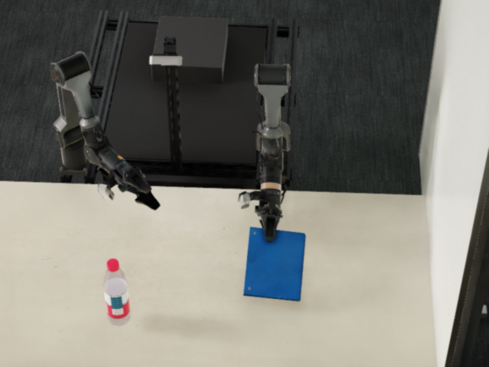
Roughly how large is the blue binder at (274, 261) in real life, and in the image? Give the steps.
Actual size ≈ 19.0 cm
Edge pixels: (271, 298), (278, 230)
Size in pixels = √((278 − 271)² + (298 − 230)²) = 68 px
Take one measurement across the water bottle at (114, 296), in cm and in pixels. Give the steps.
Actual size ≈ 6.1 cm
Edge pixels: (105, 297), (128, 295)
Size in pixels = √((128 − 105)² + (297 − 295)²) = 23 px
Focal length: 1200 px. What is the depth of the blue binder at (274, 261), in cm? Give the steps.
Depth = focal length × actual size ÷ size in pixels = 1200 × 19.0 ÷ 68 = 335.3 cm
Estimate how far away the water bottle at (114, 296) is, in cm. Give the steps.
Depth = focal length × actual size ÷ size in pixels = 1200 × 6.1 ÷ 23 = 318.3 cm
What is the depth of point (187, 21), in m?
4.042
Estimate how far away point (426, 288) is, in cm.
330.9
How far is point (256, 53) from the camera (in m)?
4.033
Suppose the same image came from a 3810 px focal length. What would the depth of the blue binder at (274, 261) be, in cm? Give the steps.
Depth = focal length × actual size ÷ size in pixels = 3810 × 19.0 ÷ 68 = 1064.6 cm
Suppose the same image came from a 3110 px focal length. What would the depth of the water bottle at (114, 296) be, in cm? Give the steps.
Depth = focal length × actual size ÷ size in pixels = 3110 × 6.1 ÷ 23 = 824.8 cm
